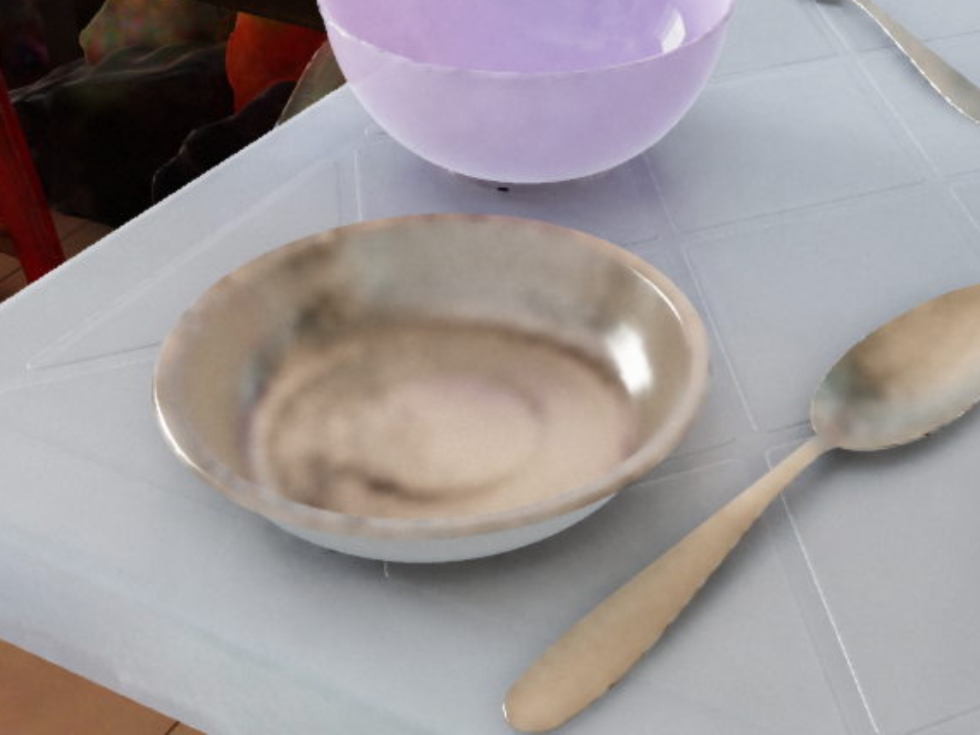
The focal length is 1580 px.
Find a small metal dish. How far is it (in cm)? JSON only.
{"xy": [396, 443], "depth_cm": 44.7}
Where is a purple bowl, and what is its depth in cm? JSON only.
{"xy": [474, 49], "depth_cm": 64.3}
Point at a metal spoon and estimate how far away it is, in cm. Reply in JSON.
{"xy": [922, 360], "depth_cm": 49.4}
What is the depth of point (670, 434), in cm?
41.1
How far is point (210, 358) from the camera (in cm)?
45.1
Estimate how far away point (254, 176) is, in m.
0.584
